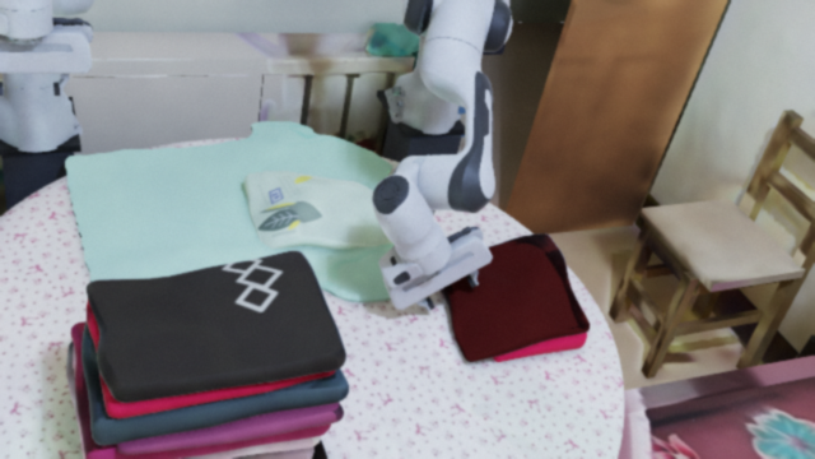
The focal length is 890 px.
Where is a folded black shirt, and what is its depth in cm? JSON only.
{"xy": [245, 334], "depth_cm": 122.4}
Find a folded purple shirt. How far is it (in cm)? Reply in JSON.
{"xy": [254, 429], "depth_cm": 120.2}
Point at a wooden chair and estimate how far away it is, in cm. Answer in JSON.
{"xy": [741, 255], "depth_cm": 262.0}
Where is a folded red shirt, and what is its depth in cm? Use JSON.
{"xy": [178, 400], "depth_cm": 114.9}
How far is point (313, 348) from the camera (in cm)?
120.4
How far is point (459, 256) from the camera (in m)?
1.591
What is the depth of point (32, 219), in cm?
169.4
